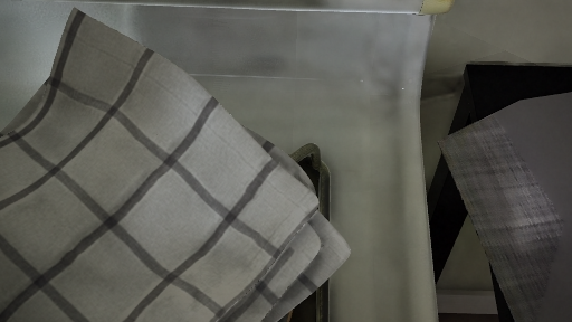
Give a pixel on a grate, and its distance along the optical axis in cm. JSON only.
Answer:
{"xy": [324, 191], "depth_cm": 50.6}

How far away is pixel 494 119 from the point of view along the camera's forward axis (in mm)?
776

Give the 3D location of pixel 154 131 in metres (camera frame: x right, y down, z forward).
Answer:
(-0.060, -0.014, 0.304)

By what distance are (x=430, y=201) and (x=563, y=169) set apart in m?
0.320

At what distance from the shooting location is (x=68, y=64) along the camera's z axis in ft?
1.040

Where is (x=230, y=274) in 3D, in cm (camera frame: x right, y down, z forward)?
(-2.4, 4.9, 28.6)

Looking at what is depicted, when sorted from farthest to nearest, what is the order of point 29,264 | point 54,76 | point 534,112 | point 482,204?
point 534,112 > point 482,204 > point 54,76 > point 29,264

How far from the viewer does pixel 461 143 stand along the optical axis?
754 millimetres

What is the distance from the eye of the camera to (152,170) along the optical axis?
11.63 inches

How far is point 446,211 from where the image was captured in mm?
1011

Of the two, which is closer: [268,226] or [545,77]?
[268,226]

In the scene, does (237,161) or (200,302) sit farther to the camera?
(237,161)

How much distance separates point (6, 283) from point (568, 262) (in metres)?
0.564

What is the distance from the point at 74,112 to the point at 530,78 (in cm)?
65.1

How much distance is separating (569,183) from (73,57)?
584 mm

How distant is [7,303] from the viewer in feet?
0.879

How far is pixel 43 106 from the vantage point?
0.325 m

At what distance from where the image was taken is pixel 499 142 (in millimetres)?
756
